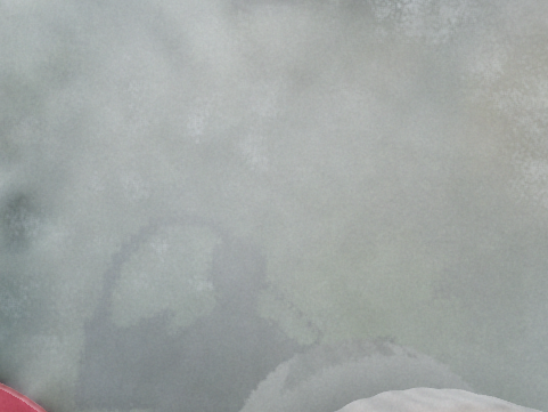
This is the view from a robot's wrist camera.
> Give the depth of the point at (2, 409) relative to the camera.
~24.2 centimetres
> Kindly provide the distance between the point at (455, 404) and the point at (414, 396).
~2.4 centimetres
> Kindly provide the distance between the point at (2, 409) and the point at (419, 409).
~11.3 centimetres
> Identify the one closer to the camera: the point at (480, 409) or the point at (433, 390).
the point at (480, 409)
